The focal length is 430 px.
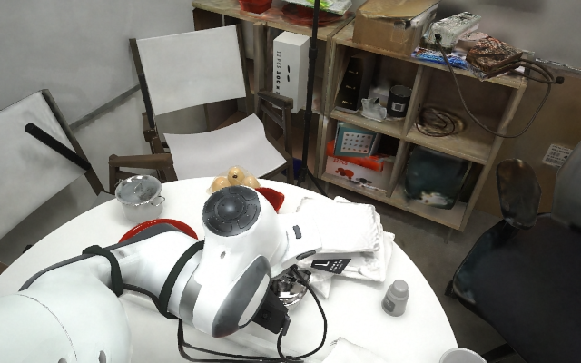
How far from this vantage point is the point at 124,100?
1.741 m

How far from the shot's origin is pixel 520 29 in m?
1.598

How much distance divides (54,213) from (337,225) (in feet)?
4.019

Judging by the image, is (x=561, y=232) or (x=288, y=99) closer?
(x=561, y=232)

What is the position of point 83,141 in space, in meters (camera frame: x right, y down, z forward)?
(-0.786, -0.154, 1.623)

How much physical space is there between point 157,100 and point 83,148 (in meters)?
0.338

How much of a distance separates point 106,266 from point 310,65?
1173 millimetres

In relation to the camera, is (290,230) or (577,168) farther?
(577,168)

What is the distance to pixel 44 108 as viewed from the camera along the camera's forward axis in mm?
1314

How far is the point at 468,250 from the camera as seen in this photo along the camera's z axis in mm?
1888

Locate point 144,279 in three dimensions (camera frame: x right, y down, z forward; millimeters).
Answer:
(-175, 118, 513)

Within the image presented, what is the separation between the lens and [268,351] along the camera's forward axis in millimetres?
734

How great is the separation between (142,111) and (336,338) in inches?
56.25

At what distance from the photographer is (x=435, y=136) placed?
1687 mm

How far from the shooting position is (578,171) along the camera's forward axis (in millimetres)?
1243

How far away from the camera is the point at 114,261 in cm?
45.1

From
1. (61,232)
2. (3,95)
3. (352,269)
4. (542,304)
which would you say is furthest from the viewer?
(3,95)
